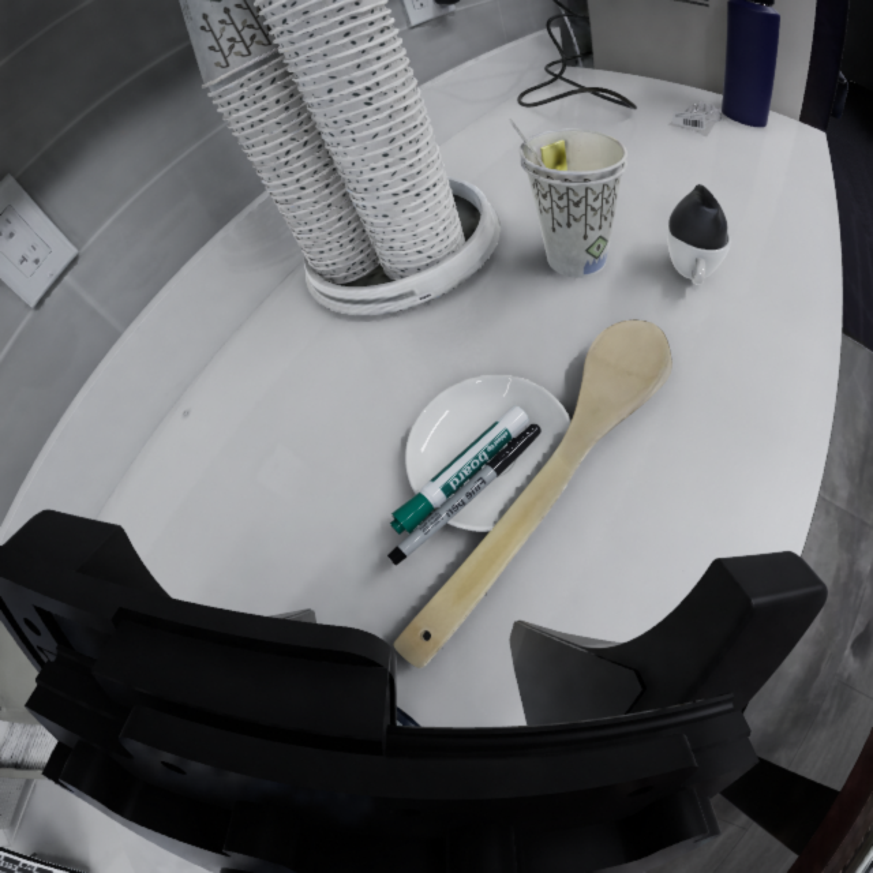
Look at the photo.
[request] What 3D move, in the hand's own frame, puts the fingertips on the wooden spoon near x=645, y=355 in metres? Return JSON. Positive means right and up and forward.
[reply] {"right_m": 0.164, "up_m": 0.060, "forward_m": 0.183}
[request] In the wrist-mounted camera's picture, how far above or below the tool's aim does the white tray near x=378, y=300 appear in metres? Return JSON. Positive means up.
[reply] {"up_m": 0.079}
[request] Quick check: fingertips to the gray black pen near x=456, y=504, along the approach axis, how far in metres? Return JSON.
[reply] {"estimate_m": 0.125}
[request] What is the Euclidean distance from the gripper fingertips to the surface at x=482, y=535 in metres? Return JSON.
[reply] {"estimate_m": 0.146}
[request] left/right distance from the fingertips to the gray black pen near x=456, y=504
In metres, please. Return JSON. Count right as positive.
[reply] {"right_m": 0.021}
[request] left/right distance from the fingertips to the paper cup near x=594, y=187
In metres, please. Return JSON. Use signs: + is right.
[reply] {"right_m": 0.129}
